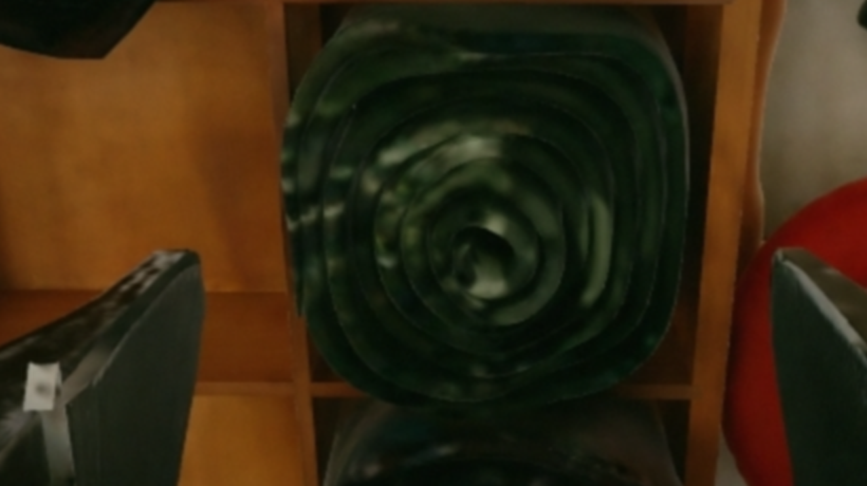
**Is the breadth of the dark green rolled cloth seen at (557,273) smaller than 3 cm?**
nope

